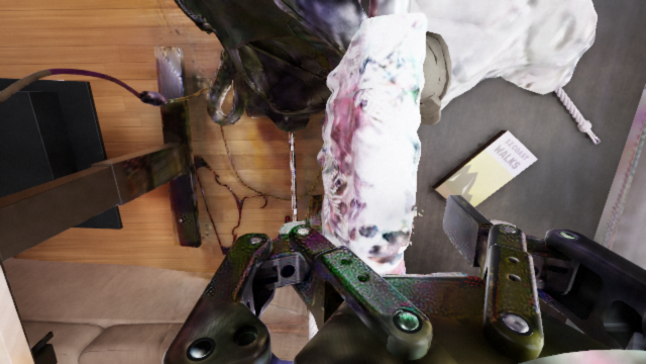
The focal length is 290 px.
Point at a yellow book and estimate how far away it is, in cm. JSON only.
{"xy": [463, 180], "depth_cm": 58.4}
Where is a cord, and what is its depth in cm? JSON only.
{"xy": [586, 126], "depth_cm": 56.3}
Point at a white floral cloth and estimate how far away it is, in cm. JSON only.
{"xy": [372, 170], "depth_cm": 16.3}
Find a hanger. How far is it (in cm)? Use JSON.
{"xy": [198, 163], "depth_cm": 105.1}
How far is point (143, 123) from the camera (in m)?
1.01
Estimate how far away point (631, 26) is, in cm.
52.3
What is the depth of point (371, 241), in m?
0.18
